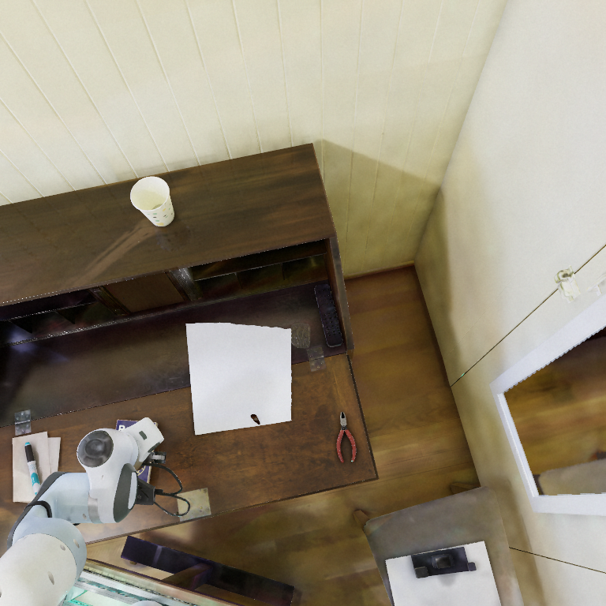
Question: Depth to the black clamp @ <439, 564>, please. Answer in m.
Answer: Depth: 1.62 meters.

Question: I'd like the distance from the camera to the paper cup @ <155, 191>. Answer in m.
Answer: Roughly 1.36 meters from the viewpoint.

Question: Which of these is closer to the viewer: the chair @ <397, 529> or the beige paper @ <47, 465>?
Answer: The beige paper sits closer.

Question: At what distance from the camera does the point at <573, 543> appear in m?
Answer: The camera is 1.42 meters from the point at <573, 543>.

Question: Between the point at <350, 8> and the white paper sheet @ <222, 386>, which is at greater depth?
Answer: Farther: the white paper sheet @ <222, 386>

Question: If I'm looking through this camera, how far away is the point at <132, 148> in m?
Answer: Its depth is about 1.37 meters.

